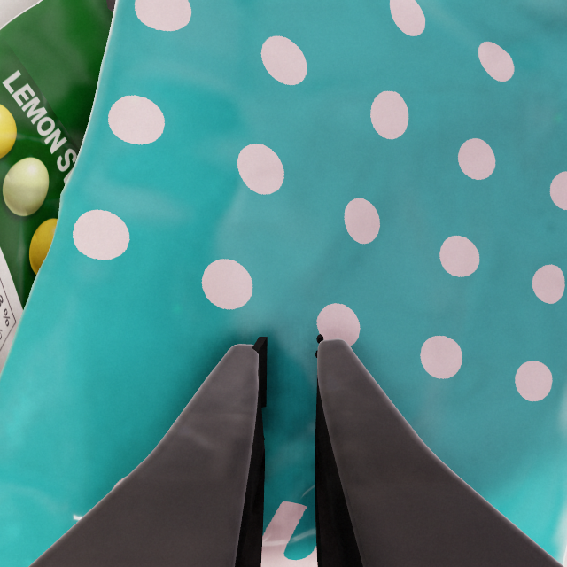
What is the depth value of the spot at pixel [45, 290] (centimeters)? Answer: Looks like 10 centimeters.
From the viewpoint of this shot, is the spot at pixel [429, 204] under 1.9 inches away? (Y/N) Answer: N
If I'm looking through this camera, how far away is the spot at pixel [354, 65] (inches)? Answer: I'd estimate 4 inches.
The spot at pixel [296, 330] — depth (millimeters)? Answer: Looks like 100 millimeters.
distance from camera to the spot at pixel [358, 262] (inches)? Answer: Somewhere near 4 inches.
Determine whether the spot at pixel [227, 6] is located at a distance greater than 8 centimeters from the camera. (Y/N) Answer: Y
